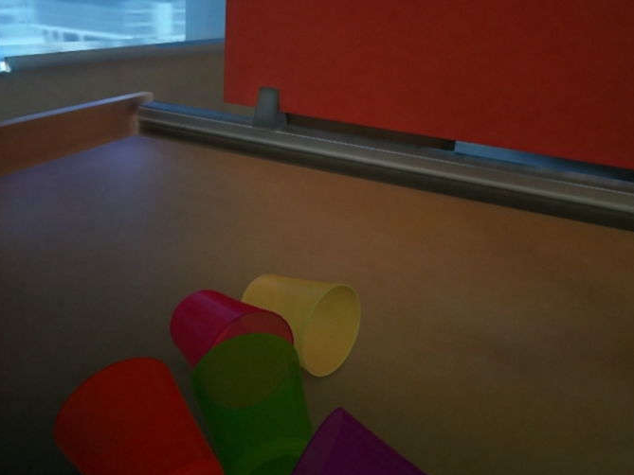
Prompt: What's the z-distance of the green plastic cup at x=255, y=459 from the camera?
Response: 295 mm

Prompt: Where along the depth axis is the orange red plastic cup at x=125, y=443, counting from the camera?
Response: 285 mm

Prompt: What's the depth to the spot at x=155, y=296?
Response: 524 mm

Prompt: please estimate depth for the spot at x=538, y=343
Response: 506 mm

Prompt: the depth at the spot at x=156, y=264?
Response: 583 mm

